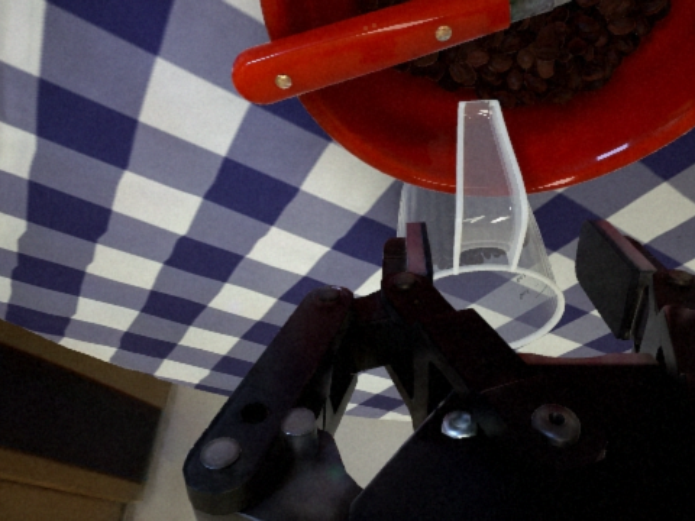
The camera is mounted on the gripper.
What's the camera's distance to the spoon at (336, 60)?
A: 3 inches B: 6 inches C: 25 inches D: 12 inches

B

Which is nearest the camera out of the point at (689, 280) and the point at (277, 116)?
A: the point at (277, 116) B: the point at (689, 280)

B

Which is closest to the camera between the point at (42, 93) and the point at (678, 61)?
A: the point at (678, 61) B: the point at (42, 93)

A

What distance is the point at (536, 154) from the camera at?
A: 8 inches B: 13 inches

A

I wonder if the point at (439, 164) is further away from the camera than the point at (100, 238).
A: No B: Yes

A

